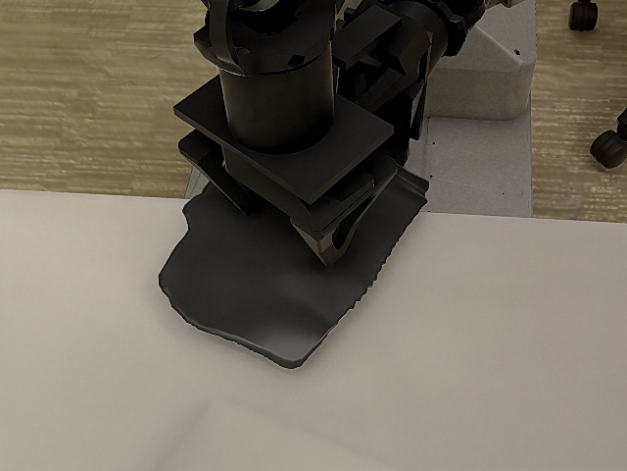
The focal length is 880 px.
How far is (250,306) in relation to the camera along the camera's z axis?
1.735 feet

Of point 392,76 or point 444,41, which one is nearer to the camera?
point 392,76

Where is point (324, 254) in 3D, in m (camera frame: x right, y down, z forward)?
(0.006, 0.011, 0.509)

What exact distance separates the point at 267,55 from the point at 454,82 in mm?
938

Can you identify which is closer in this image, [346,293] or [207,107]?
[207,107]

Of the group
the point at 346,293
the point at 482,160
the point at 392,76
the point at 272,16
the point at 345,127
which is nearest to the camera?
the point at 272,16

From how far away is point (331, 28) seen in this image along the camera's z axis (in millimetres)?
421

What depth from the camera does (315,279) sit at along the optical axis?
1.774 feet

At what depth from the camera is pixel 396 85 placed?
588mm

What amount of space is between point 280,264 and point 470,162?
808mm

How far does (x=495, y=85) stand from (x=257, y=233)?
0.827 meters

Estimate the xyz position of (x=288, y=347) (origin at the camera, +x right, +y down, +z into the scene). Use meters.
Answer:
(-0.015, 0.066, 0.519)

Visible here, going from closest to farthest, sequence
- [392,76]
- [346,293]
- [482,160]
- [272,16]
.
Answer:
[272,16], [346,293], [392,76], [482,160]

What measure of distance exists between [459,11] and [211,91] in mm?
285

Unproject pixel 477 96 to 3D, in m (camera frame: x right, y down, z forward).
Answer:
(0.244, -0.207, 1.316)

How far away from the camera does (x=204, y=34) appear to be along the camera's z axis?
411mm

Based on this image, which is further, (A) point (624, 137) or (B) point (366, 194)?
(A) point (624, 137)

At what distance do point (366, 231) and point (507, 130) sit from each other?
836mm

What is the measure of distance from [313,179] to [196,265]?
137 mm

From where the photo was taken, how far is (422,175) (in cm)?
129.5

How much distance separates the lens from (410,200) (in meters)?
0.576

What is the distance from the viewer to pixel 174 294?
54.3 centimetres

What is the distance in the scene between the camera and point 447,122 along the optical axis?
1353 millimetres
